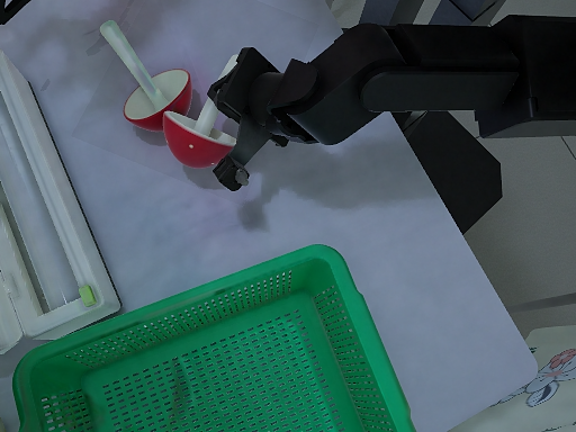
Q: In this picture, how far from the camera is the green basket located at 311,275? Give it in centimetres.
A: From the lens, the green basket located at 311,275 is about 59.5 centimeters away.
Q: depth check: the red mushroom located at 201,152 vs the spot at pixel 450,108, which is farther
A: Given the red mushroom located at 201,152 and the spot at pixel 450,108, the farther one from the lens is the red mushroom located at 201,152.
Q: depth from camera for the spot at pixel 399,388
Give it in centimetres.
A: The spot at pixel 399,388 is at a depth of 52.2 centimeters.
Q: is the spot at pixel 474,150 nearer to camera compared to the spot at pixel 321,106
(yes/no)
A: No.
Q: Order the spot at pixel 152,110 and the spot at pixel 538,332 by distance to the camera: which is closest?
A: Comparing the spot at pixel 152,110 with the spot at pixel 538,332, the nearer to the camera is the spot at pixel 152,110.
